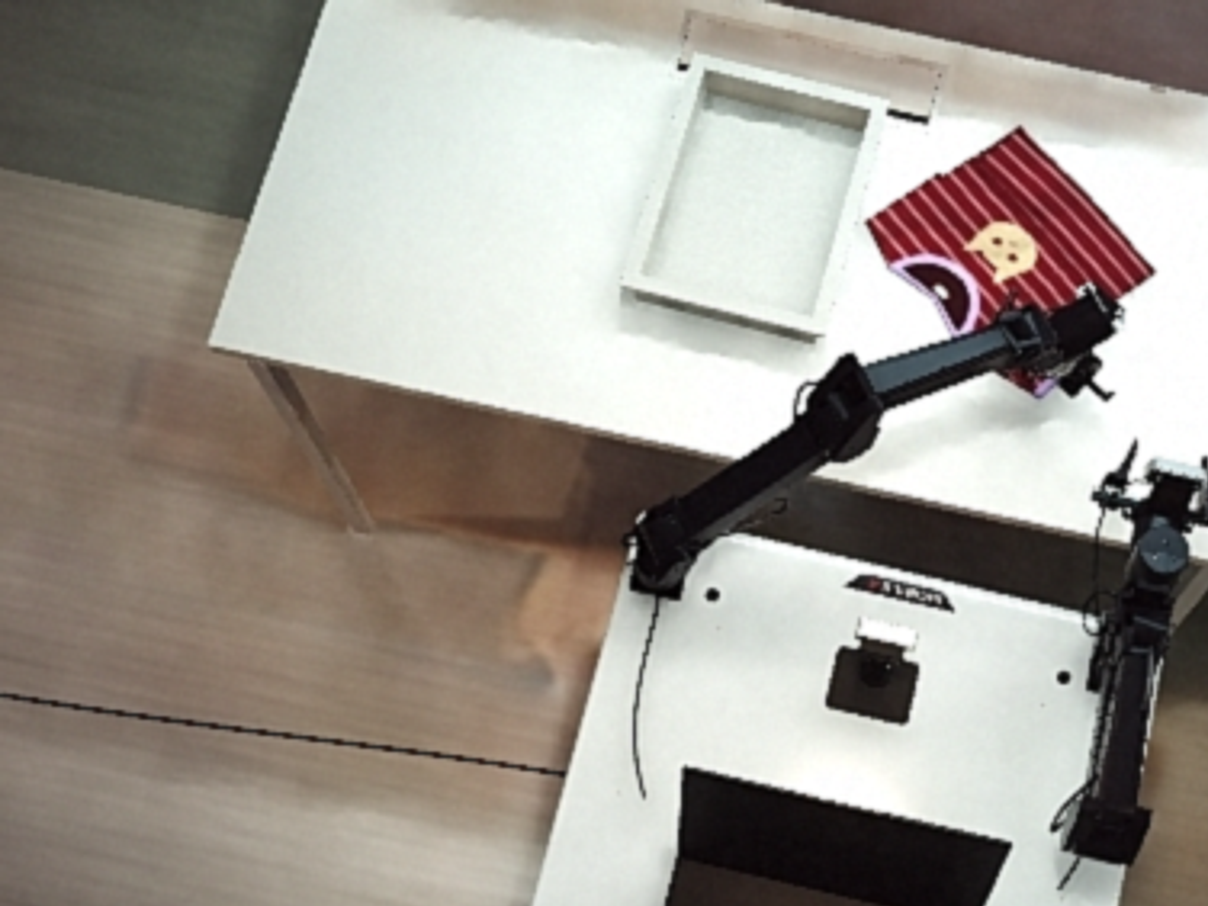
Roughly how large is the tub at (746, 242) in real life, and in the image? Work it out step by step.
Actual size ≈ 37.0 cm
Edge pixels: (719, 320), (787, 74)
Size in the image = sqrt((787 - 719)^2 + (320 - 74)^2) = 255 px
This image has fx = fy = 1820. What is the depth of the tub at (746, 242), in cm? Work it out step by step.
Depth = focal length * actual size / size in the image = 1820 * 37.0 / 255 = 264.1 cm
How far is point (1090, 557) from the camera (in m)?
3.21
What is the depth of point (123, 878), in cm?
297.5
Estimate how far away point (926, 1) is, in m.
2.54
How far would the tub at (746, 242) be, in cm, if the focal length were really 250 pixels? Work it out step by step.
Depth = focal length * actual size / size in the image = 250 * 37.0 / 255 = 36.3 cm
